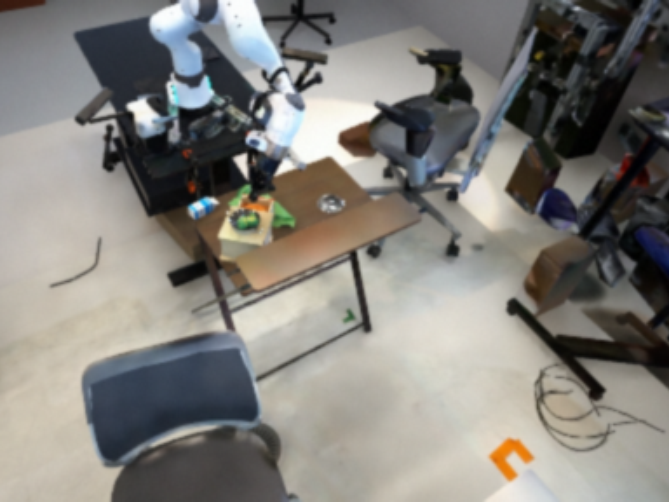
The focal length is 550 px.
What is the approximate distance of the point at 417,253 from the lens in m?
2.87

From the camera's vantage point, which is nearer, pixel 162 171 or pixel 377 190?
pixel 162 171

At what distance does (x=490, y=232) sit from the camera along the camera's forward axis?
118.56 inches

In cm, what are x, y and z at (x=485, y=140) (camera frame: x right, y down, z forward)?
(63.0, -46.5, 235.8)

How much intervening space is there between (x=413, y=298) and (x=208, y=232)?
1.17 m

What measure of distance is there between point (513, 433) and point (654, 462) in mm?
530

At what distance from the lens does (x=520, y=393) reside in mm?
2366

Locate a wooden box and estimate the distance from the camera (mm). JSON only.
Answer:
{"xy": [234, 246], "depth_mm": 1750}

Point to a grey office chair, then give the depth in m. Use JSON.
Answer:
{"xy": [445, 126], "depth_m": 2.694}

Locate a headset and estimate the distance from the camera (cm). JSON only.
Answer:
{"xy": [154, 122], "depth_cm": 196.1}

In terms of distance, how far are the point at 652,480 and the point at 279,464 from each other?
4.619 feet

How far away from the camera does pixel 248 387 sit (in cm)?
148.6

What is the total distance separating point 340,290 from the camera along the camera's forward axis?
104.75 inches

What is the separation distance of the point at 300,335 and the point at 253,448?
0.84 metres

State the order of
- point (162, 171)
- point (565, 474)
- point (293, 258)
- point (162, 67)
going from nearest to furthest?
point (293, 258), point (162, 171), point (565, 474), point (162, 67)

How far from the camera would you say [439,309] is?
263.1cm

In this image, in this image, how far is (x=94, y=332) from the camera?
2.38 meters

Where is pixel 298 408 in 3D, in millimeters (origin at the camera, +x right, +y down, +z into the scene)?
(-146, 641, 2226)

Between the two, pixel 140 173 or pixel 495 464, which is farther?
pixel 140 173

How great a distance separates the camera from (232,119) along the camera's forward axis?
2195mm
